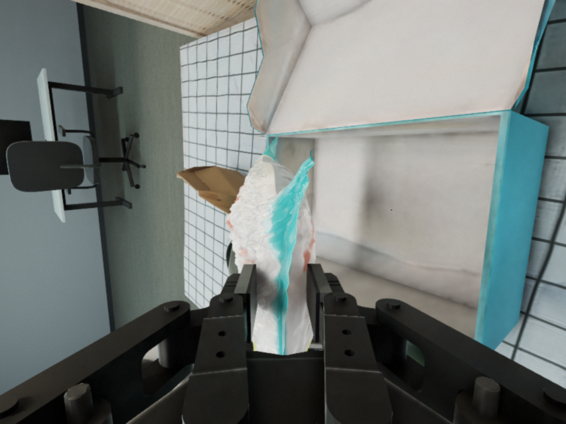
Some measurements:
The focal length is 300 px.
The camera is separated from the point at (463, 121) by 0.243 m.
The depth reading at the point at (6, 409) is 0.063 m.
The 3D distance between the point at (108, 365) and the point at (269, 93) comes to 0.383 m.
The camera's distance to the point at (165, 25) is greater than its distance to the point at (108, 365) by 0.600 m.
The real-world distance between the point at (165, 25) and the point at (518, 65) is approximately 0.706 m.
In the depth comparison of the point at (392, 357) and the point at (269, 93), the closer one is the point at (392, 357).
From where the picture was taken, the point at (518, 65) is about 0.213 m away.
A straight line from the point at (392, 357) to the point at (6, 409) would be 0.104 m long.
